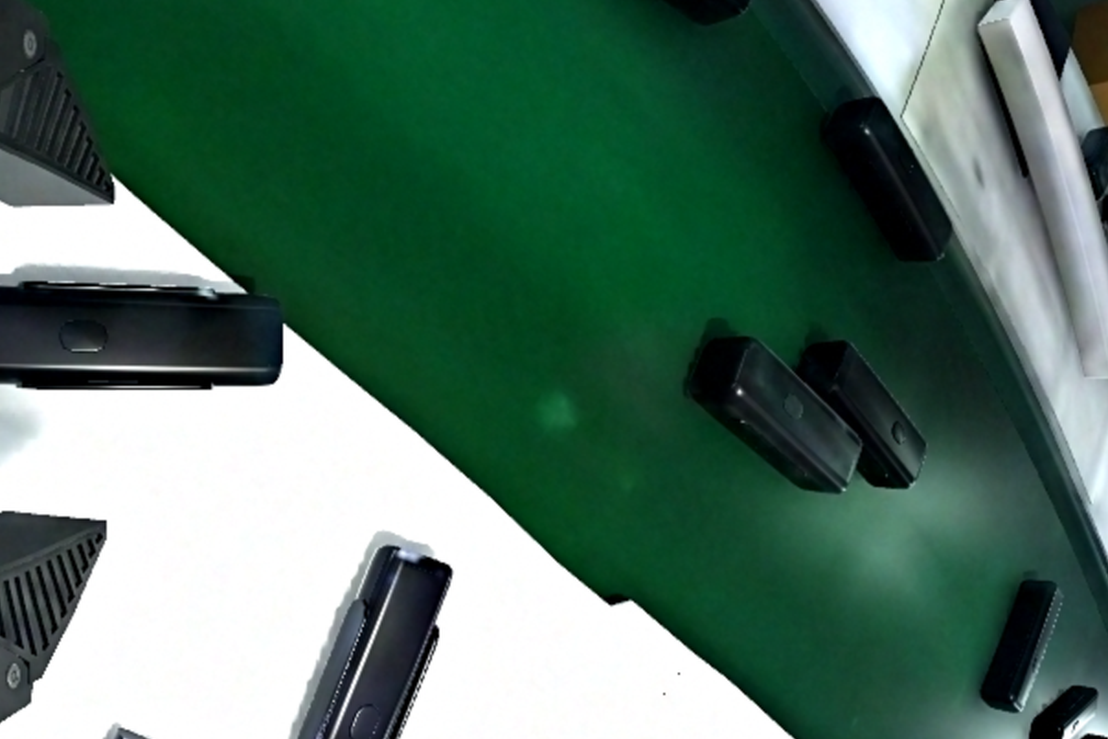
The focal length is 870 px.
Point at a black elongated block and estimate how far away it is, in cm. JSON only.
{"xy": [169, 320], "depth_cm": 23.7}
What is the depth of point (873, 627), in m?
0.42
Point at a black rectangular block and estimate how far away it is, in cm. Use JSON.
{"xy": [879, 136], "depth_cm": 39.0}
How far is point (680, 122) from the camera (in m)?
0.37
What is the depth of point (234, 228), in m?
0.27
